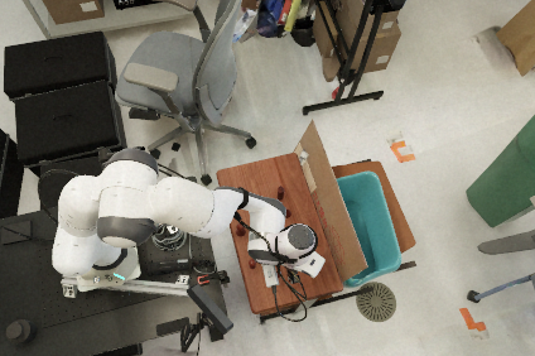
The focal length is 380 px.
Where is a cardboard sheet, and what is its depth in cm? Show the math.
Position in the image: (337, 220)
Opposite edges: (304, 133), (355, 275)
Size in the image = √((355 − 304)² + (275 − 133)²) = 151 px
Actual size ≈ 59.7 cm
Distance = focal length × actual size / size in the image = 380 × 59.7 / 151 = 150.2 cm
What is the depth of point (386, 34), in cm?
237.5
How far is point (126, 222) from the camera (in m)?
0.74
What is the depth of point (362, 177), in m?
1.51
